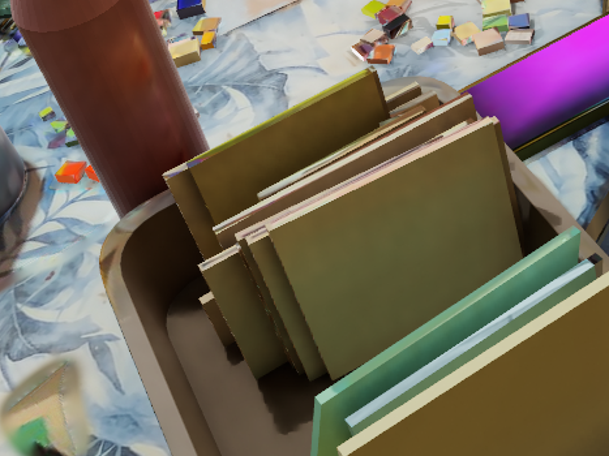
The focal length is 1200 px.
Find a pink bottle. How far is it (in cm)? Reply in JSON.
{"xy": [124, 110], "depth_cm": 72.5}
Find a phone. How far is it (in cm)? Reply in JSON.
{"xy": [592, 77], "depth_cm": 81.2}
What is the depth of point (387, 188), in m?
0.621
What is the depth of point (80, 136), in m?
0.752
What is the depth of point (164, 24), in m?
1.008
